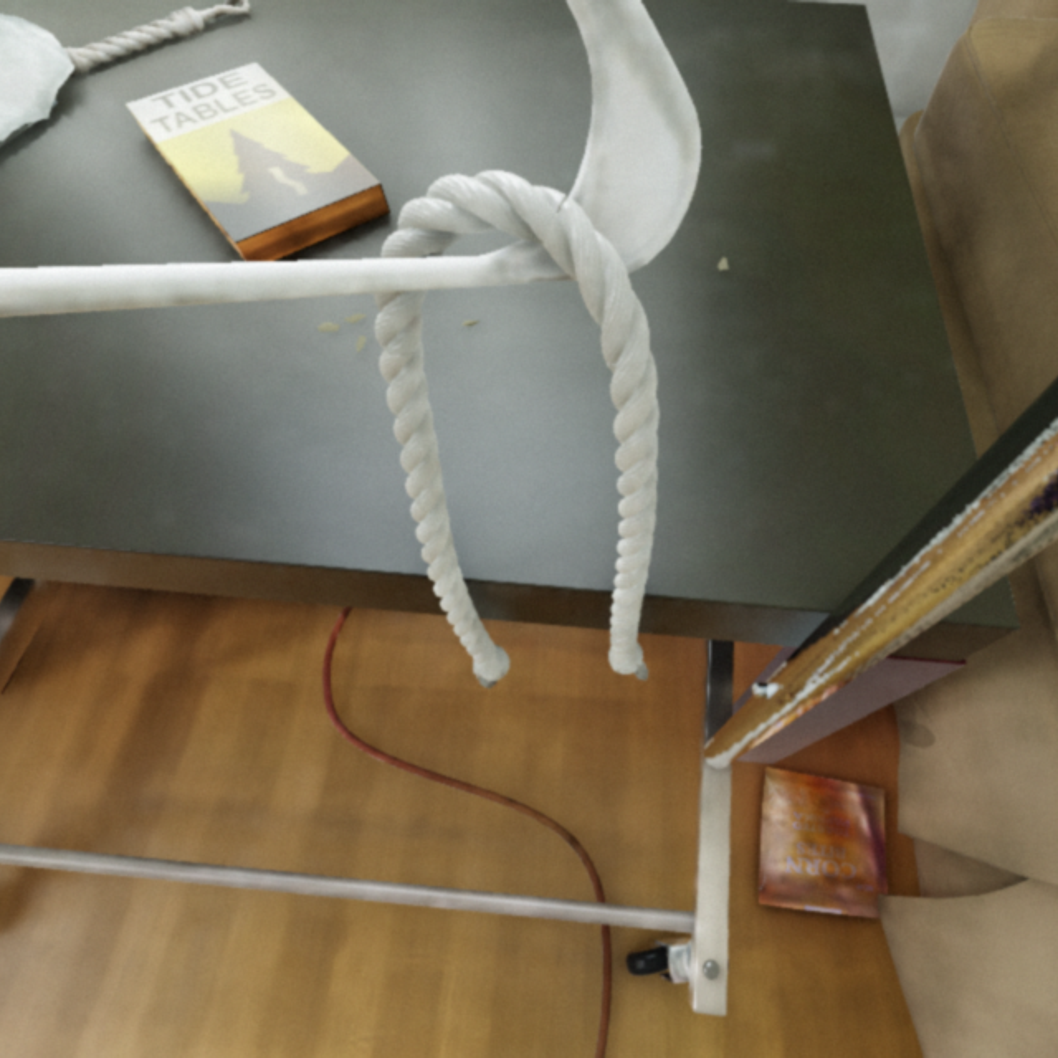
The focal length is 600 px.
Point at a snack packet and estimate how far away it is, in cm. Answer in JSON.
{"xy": [845, 825], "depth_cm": 59.8}
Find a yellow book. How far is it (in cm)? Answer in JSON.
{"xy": [260, 167], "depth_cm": 36.3}
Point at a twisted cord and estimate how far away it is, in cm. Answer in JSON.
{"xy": [556, 214], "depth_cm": 12.9}
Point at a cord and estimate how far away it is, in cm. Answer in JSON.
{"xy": [108, 52], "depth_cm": 44.7}
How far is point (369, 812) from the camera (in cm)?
62.4
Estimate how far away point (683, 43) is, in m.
0.477
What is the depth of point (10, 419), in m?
0.296
